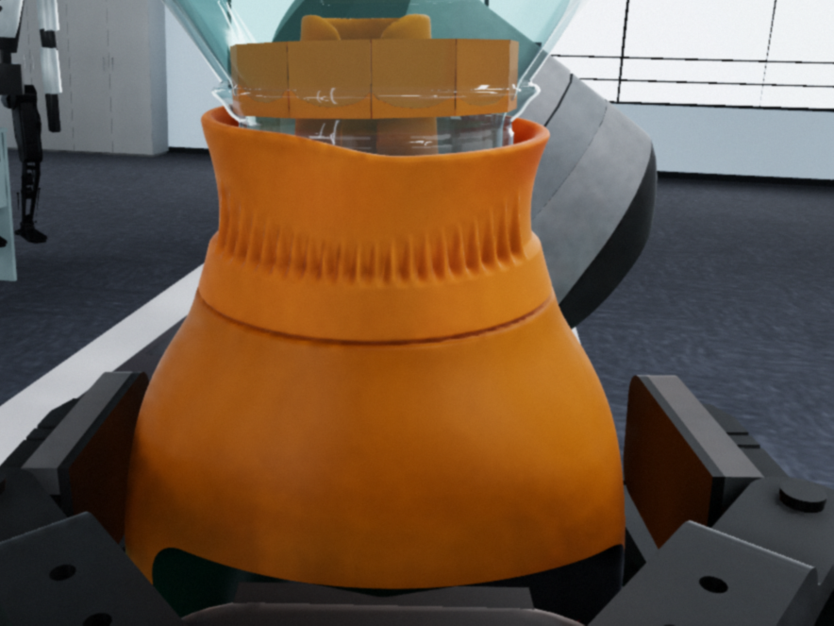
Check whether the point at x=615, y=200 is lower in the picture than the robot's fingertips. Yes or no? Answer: No.
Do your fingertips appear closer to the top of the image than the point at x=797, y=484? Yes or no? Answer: Yes.
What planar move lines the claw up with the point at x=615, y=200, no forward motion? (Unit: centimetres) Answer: 9.1 centimeters to the right and 0.5 centimeters up, roughly.
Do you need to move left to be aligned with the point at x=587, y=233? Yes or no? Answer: No.
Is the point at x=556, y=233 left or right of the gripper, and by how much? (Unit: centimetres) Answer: I'd say 6.8 centimeters to the right.
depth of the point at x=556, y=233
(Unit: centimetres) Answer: Somewhere near 32.8 centimeters.
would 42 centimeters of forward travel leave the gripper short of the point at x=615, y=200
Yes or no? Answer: No.
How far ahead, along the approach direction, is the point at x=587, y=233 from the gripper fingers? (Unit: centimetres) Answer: It's 18.2 centimeters.
